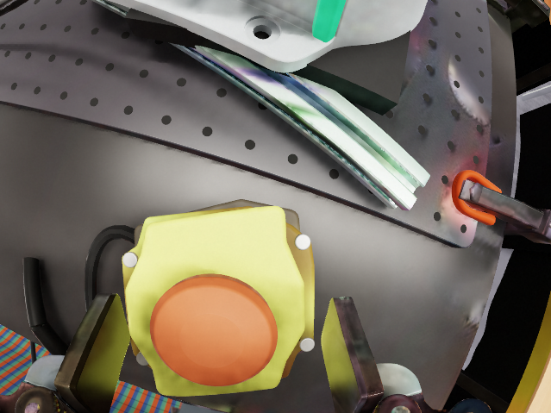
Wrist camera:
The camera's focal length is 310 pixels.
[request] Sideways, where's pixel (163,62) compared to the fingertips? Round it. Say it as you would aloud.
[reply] left by four centimetres
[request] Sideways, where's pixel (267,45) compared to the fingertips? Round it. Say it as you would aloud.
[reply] right by two centimetres
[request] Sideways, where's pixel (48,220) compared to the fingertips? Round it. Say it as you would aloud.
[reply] left by twelve centimetres
